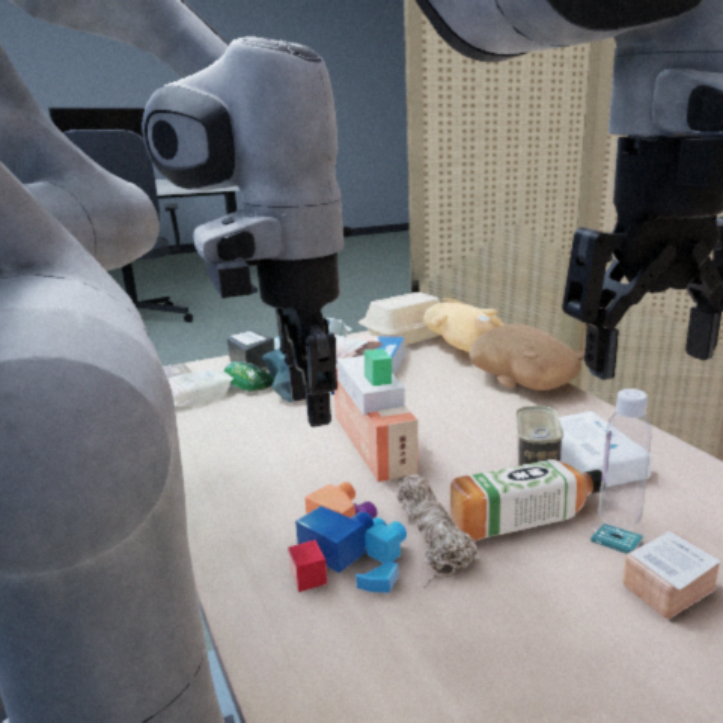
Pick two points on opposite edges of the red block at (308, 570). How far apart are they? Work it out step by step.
Real size: about 4.6 cm
Opposite edges: (302, 543), (313, 587)
Size in pixels = sqrt((313 - 302)^2 + (587 - 543)^2) = 45 px
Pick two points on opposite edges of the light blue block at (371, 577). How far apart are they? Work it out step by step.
Real size: about 4.3 cm
Opposite edges: (355, 577), (397, 577)
Size in pixels = 397 - 355 = 42 px
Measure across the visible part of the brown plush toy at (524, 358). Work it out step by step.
Real size: about 11.7 cm
Opposite edges: (511, 386), (539, 330)
Size in pixels = sqrt((539 - 511)^2 + (386 - 330)^2) = 63 px
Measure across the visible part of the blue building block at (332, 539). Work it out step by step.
Real size: about 7.6 cm
Opposite edges: (297, 535), (364, 543)
Size in pixels = sqrt((364 - 297)^2 + (543 - 535)^2) = 67 px
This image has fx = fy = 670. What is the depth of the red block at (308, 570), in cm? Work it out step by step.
Depth = focal length * real size / size in pixels = 670 * 4.6 / 45 = 68.5 cm
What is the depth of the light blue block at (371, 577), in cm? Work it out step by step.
Depth = focal length * real size / size in pixels = 670 * 4.3 / 42 = 68.6 cm
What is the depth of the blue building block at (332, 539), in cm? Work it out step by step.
Depth = focal length * real size / size in pixels = 670 * 7.6 / 67 = 76.0 cm
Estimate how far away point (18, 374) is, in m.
0.241
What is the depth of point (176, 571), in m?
0.377
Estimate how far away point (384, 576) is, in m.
0.688
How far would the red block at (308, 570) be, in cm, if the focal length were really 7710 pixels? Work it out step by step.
Depth = focal length * real size / size in pixels = 7710 * 4.6 / 45 = 788.1 cm
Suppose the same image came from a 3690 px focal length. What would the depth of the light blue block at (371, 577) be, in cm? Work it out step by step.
Depth = focal length * real size / size in pixels = 3690 * 4.3 / 42 = 377.8 cm
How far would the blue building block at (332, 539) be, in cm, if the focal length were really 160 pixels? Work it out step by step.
Depth = focal length * real size / size in pixels = 160 * 7.6 / 67 = 18.1 cm
